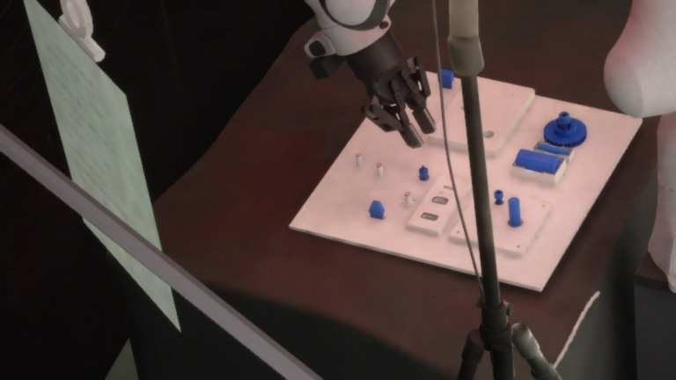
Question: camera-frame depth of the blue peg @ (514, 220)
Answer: 3.65m.

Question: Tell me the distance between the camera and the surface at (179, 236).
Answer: 3.73m.

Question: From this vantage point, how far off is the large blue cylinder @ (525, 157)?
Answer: 3.73m.

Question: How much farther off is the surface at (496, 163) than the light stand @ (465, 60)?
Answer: 0.72m.

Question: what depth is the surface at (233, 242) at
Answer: 3.71m.

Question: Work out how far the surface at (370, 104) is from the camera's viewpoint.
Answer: 3.64m.

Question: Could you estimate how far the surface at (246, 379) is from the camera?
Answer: 3.72m.

